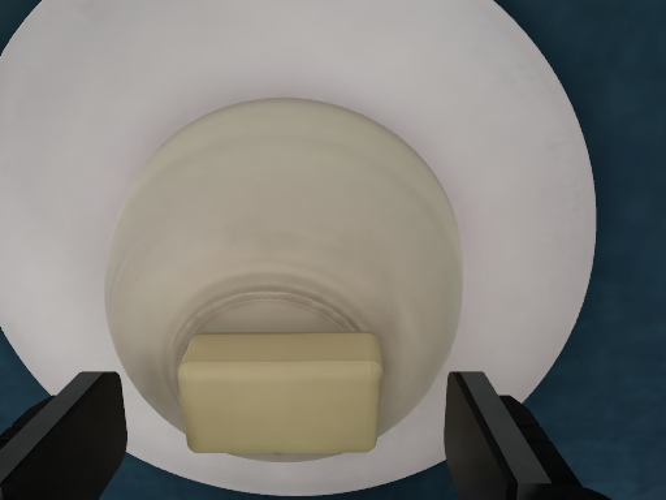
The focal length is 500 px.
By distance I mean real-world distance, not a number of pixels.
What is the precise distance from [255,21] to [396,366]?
0.100 metres

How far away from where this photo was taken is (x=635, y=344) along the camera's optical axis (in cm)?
19.5

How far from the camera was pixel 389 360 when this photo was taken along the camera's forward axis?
0.122 metres

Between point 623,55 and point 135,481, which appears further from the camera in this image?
point 135,481

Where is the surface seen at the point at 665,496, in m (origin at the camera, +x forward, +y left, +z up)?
(0.232, -0.155, -0.115)

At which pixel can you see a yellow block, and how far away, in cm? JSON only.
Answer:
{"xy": [297, 395], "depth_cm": 10.3}

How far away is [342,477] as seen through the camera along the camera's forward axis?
20.5cm

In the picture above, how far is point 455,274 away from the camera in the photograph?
13.7 cm

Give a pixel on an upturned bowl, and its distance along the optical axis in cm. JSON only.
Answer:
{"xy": [223, 227], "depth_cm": 11.3}

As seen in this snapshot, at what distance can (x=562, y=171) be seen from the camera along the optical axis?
0.493ft

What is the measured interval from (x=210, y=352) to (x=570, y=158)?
0.116 metres

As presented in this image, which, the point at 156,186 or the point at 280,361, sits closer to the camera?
the point at 280,361

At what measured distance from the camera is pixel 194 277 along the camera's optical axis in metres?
0.113

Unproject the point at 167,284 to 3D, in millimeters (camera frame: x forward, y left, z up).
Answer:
(116, 39, -8)

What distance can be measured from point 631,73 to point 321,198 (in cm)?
11.0

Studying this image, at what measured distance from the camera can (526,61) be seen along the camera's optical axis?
13.6 centimetres

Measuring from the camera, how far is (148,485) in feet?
0.752

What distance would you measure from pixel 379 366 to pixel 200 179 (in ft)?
0.198

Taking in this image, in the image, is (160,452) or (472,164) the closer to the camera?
(472,164)
